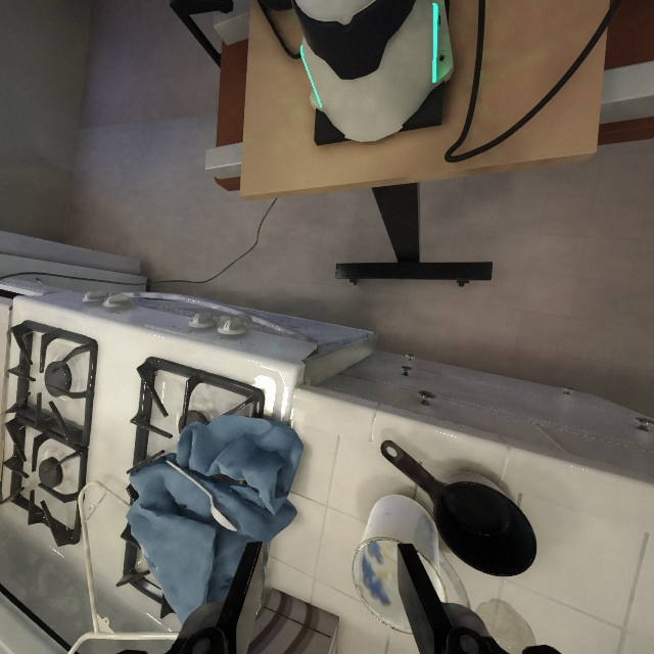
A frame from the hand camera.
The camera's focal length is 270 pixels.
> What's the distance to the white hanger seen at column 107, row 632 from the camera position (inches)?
15.8 in.
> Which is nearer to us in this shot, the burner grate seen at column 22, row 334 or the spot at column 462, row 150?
The spot at column 462, row 150.
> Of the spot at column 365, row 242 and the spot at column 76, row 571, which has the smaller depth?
The spot at column 76, row 571.
